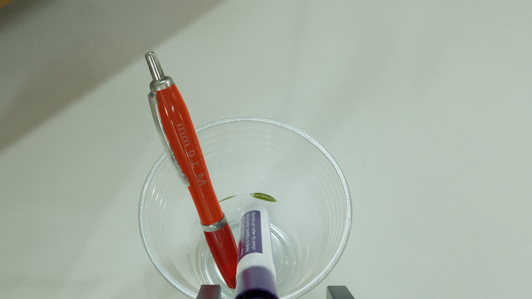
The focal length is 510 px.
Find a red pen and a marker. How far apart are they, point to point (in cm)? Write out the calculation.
Red pen: at (166, 104), depth ≈ 21.9 cm
Marker: at (262, 254), depth ≈ 21.5 cm
Gap across the image ≈ 7.6 cm
Depth gap = 21.9 − 21.5 = 0.4 cm
Straight-line distance = √(gap across the image² + depth gap²) = √(7.6² + 0.4²) = 7.6 cm
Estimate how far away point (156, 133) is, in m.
0.331
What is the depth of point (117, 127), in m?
0.333
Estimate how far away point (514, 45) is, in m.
0.366
